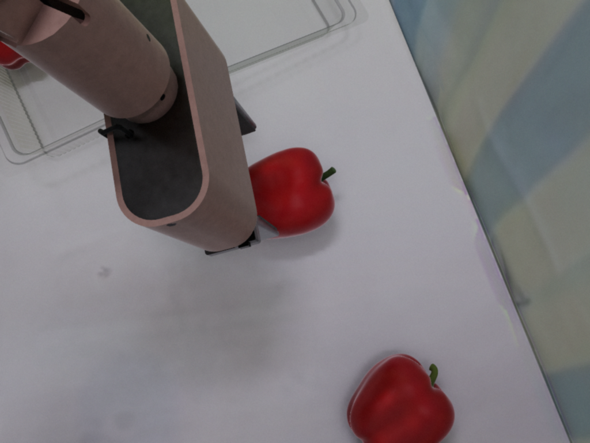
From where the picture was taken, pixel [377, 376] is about 55.7 cm away.
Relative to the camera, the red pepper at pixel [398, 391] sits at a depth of 53.9 cm.
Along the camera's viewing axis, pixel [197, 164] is 35.8 cm out.
